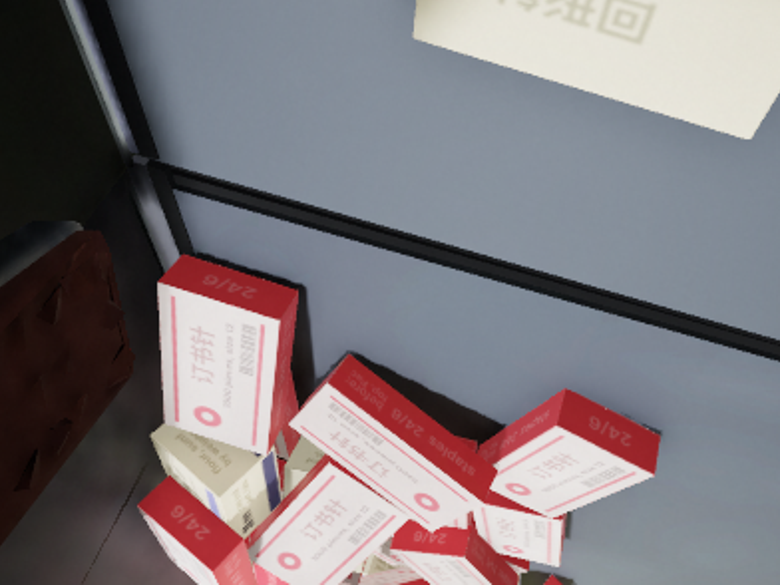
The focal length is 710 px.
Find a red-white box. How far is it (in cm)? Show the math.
Position in the image: (309, 542)
Edges: (285, 497), (359, 564)
Size in pixels = √((359 - 285)² + (564 - 497)²) = 100 px
True size ≈ 4.0 cm
Depth = focal length × true size / size in pixels = 710 × 4.0 / 100 = 28.4 cm
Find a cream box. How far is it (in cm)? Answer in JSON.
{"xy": [249, 488], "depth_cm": 26.0}
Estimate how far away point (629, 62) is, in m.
0.099
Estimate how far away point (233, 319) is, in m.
0.214
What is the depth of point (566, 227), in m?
0.170
